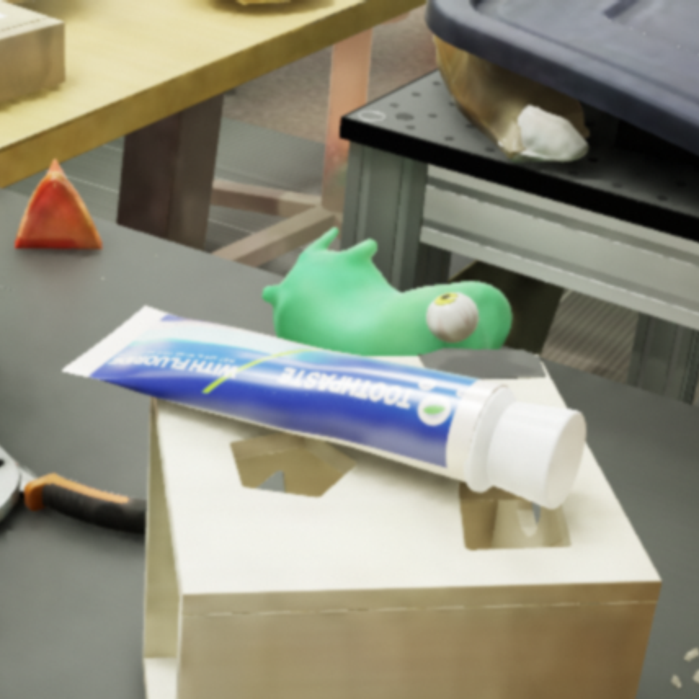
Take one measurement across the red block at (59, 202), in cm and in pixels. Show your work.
Physical size ≈ 5.0 cm
Edge pixels: (58, 248), (60, 168)
Size in pixels = √((60 − 58)² + (248 − 168)²) = 80 px
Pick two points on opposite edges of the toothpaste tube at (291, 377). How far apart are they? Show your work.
Physical size ≈ 3.1 cm
Edge pixels: (276, 429), (301, 344)
Size in pixels = √((301 − 276)² + (429 − 344)²) = 89 px
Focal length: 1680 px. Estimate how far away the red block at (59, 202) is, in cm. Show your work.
Distance from the camera = focal length × physical size ÷ size in pixels = 1680 × 5.0 ÷ 80 = 105.0 cm
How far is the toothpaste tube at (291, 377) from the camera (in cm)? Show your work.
Distance from the camera = focal length × physical size ÷ size in pixels = 1680 × 3.1 ÷ 89 = 58.5 cm
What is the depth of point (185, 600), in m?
0.479
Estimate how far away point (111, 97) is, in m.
1.150
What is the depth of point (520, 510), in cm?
60.8
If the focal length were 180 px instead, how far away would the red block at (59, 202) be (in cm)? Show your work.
Distance from the camera = focal length × physical size ÷ size in pixels = 180 × 5.0 ÷ 80 = 11.2 cm
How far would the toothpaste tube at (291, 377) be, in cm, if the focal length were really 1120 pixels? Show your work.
Distance from the camera = focal length × physical size ÷ size in pixels = 1120 × 3.1 ÷ 89 = 39.0 cm
